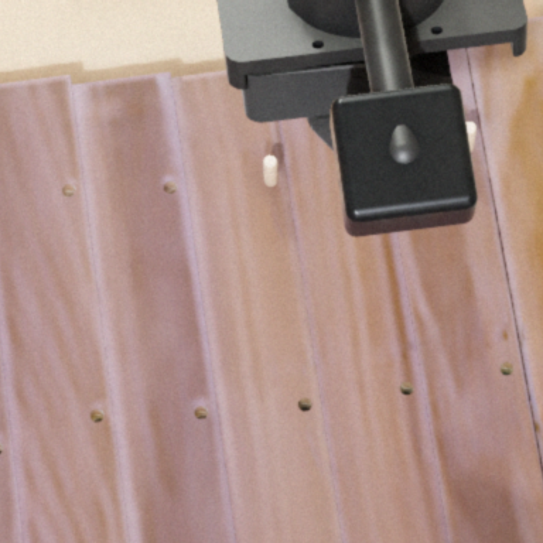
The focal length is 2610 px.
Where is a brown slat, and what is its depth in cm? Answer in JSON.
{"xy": [41, 349], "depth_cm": 101.7}
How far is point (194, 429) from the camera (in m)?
1.007
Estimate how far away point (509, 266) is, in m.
1.033
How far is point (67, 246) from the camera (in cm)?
103.2
